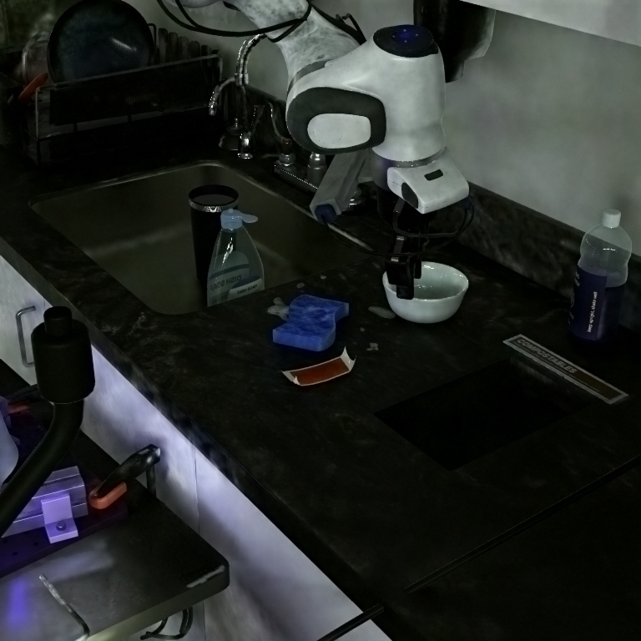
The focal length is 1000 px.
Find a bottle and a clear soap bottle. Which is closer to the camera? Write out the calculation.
Bottle: at (601, 306), depth: about 130.4 cm
Clear soap bottle: at (238, 254), depth: about 148.4 cm
Compare the depths: 130.4 < 148.4
Closer to the camera: bottle
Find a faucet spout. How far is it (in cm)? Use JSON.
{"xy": [244, 74], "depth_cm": 167.8}
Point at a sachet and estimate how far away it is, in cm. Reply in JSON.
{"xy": [308, 377], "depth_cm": 124.3}
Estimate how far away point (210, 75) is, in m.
2.055
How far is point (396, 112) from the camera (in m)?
1.090
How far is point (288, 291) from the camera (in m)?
1.457
